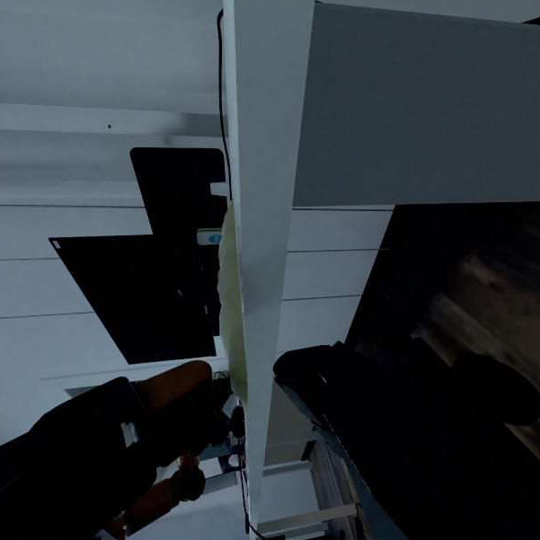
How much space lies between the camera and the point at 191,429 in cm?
8.4

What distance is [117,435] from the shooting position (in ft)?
0.216

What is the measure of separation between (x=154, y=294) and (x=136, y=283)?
6.5 cm

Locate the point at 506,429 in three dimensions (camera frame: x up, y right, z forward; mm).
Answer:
(-290, 432, 433)

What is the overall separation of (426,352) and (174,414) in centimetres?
67.3

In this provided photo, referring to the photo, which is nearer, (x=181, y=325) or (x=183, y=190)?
(x=183, y=190)

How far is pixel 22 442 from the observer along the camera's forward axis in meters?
0.062

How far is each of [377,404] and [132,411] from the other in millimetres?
71

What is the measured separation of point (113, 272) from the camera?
635mm

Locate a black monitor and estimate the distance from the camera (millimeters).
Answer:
(147, 305), 738 millimeters

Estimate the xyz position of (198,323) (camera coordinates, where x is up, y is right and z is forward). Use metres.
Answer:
(-0.197, -0.280, 0.833)

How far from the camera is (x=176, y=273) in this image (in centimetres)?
67.3

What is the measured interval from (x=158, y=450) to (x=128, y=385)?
0.024 meters

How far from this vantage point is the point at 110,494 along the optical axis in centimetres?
6.8

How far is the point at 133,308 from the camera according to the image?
0.736 meters

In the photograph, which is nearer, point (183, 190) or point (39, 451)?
point (39, 451)

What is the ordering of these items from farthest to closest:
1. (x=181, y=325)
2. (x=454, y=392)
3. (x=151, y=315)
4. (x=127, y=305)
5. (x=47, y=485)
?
(x=181, y=325), (x=151, y=315), (x=127, y=305), (x=454, y=392), (x=47, y=485)

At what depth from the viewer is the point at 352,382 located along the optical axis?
0.206 feet
